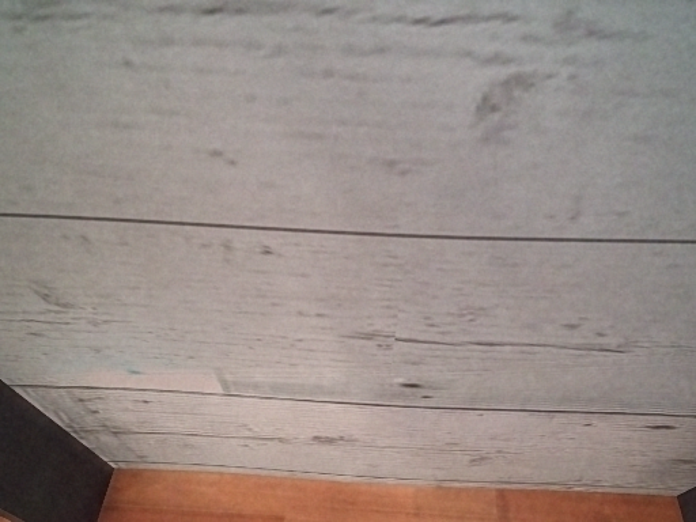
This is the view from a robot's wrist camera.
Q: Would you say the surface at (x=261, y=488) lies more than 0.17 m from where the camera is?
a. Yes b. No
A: a.
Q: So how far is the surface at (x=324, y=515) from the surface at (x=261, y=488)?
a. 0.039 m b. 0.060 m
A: a.
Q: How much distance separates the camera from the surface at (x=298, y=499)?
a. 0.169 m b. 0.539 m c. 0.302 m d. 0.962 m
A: c.
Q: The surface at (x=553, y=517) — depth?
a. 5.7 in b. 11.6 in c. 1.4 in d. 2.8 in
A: b.
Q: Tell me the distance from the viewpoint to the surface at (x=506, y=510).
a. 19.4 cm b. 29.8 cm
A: b.
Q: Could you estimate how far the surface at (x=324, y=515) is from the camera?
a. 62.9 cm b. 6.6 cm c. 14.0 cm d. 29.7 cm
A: d.
